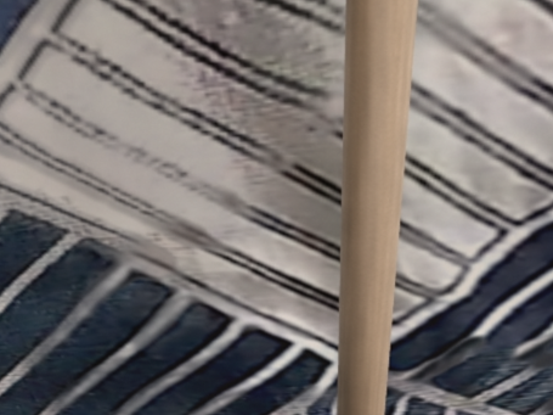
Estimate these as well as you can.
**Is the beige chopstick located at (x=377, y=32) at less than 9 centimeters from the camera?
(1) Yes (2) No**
(1) Yes

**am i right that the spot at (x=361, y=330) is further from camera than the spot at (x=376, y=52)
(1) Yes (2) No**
(1) Yes

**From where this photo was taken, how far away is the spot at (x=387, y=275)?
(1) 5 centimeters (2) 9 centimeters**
(2) 9 centimeters

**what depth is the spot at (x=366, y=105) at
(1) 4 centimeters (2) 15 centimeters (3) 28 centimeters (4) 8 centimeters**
(4) 8 centimeters

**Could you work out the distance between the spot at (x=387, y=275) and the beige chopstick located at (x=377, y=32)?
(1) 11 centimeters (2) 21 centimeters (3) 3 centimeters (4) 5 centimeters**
(3) 3 centimeters

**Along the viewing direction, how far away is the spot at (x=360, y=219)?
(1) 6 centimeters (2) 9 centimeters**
(2) 9 centimeters

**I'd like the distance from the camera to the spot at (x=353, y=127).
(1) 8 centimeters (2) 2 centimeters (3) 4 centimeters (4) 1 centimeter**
(1) 8 centimeters

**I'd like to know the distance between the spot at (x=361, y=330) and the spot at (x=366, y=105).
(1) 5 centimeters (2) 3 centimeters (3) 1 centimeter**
(2) 3 centimeters

